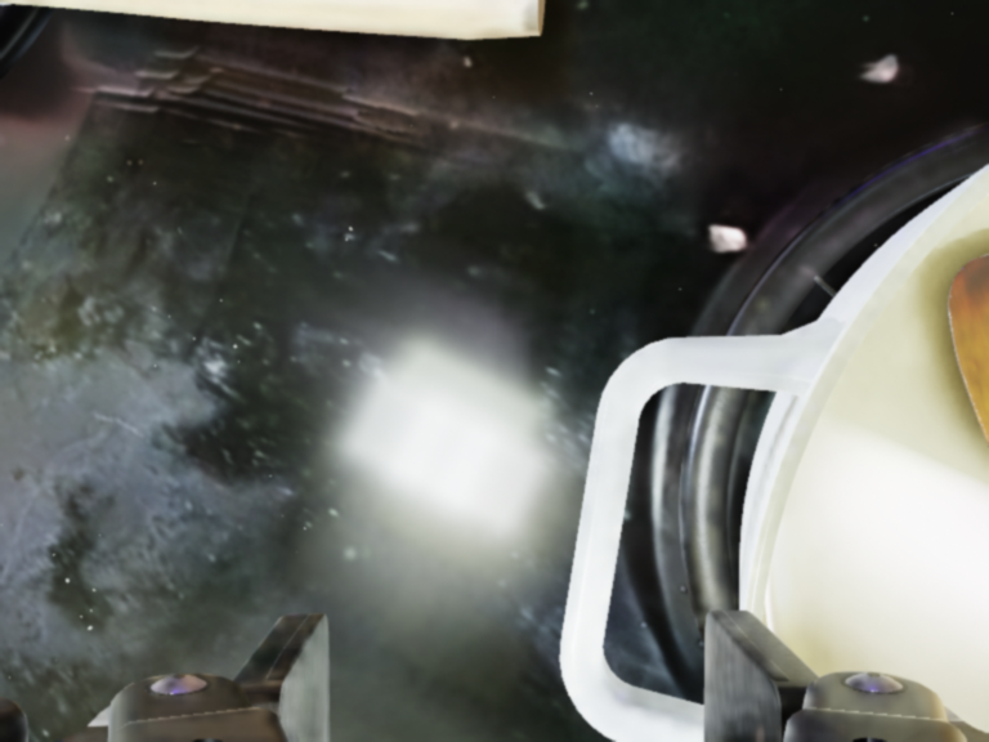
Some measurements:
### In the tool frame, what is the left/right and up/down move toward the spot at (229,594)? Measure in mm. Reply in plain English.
To line the gripper up with the spot at (229,594) in its own frame, it should move 85 millimeters left and 27 millimeters down.

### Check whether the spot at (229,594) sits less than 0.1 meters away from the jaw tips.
No

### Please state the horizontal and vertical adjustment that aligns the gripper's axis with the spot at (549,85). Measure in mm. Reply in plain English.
Aligning the claw with the spot at (549,85) in the tool frame takes 13 millimeters right and 125 millimeters up.

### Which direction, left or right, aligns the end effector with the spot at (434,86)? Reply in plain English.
To reach the spot at (434,86), the hand has to go left.

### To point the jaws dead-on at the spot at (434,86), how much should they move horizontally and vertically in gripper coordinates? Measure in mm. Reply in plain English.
The alignment correction needed for the spot at (434,86) in the tool frame is 20 millimeters left and 125 millimeters up.

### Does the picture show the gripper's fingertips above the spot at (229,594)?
No.

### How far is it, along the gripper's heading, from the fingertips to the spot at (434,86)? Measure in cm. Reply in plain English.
Along where the gripper points, the separation between its tips and the spot at (434,86) is 17.1 centimeters.

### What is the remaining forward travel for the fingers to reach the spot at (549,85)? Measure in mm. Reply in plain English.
The along-axis distance from the fingertips to the spot at (549,85) works out to 166 millimeters.

